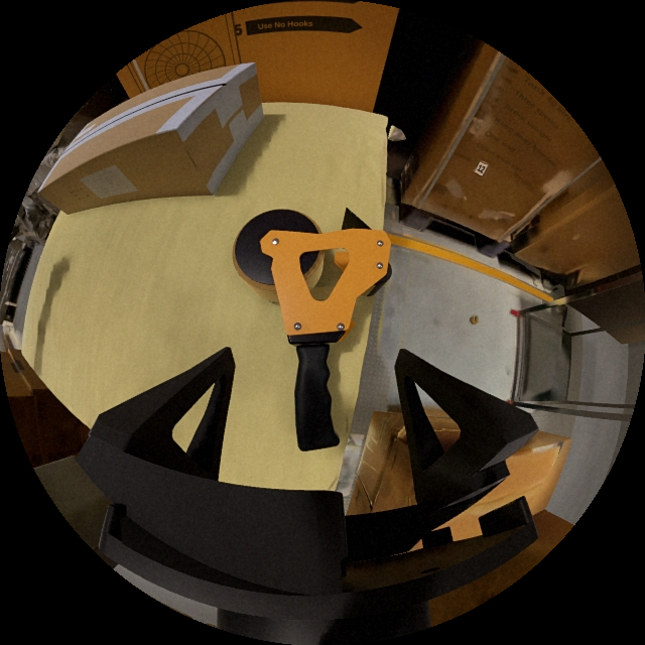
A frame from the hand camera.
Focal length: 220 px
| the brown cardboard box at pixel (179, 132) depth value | 159 millimetres. |
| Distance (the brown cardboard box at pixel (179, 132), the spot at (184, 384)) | 295 millimetres. |
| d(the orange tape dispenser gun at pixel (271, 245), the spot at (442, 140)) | 623 millimetres. |
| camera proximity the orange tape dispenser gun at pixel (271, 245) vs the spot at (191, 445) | The spot at (191, 445). |
